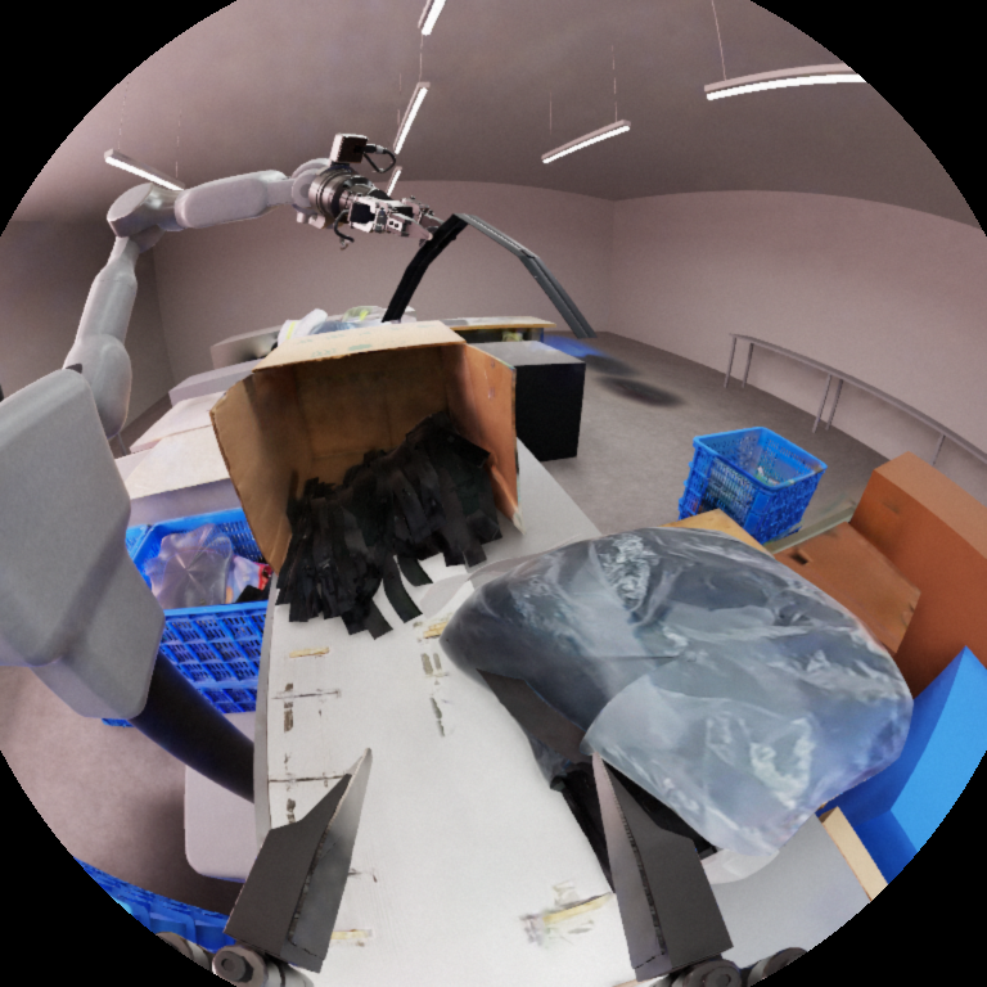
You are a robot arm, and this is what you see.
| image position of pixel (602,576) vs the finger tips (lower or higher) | Higher |
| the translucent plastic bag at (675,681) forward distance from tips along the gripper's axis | 171 millimeters |
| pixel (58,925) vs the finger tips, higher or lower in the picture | Lower |
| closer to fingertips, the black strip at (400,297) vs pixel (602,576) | Pixel (602,576) |
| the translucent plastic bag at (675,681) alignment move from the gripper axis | 158 millimeters to the right and 132 millimeters down |
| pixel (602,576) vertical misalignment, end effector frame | 88 millimeters down |
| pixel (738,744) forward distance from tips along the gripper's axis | 109 millimeters |
